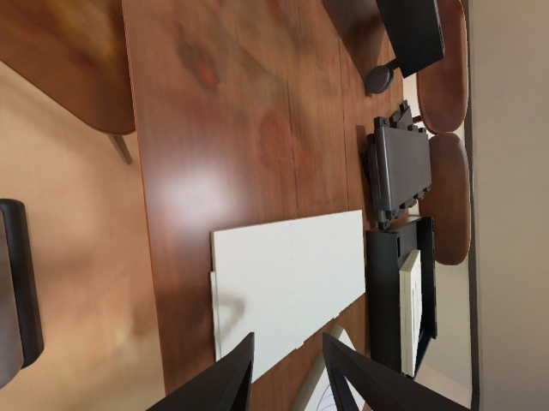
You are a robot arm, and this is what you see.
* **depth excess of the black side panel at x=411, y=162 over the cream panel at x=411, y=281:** 107 mm
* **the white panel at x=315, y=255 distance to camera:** 233 mm
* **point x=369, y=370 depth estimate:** 62 mm
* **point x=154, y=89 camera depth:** 132 mm
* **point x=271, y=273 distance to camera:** 187 mm
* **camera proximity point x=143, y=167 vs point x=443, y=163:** point x=143, y=167
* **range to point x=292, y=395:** 216 mm
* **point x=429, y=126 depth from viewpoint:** 600 mm
